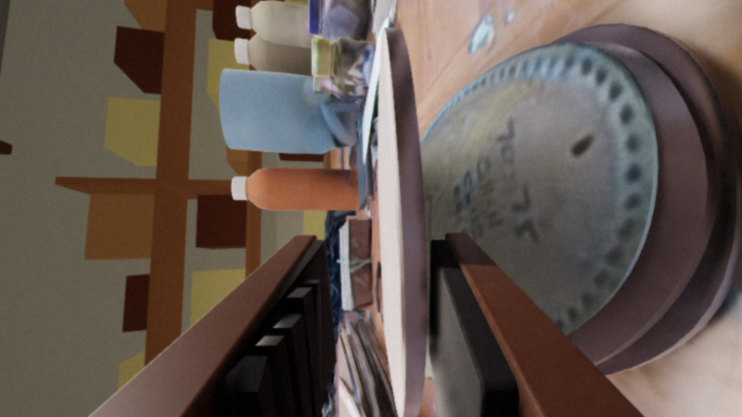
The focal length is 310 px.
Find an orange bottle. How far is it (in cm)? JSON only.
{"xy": [283, 183], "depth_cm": 51.8}
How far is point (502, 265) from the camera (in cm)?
13.4
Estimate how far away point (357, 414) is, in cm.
26.2
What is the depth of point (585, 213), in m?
0.094
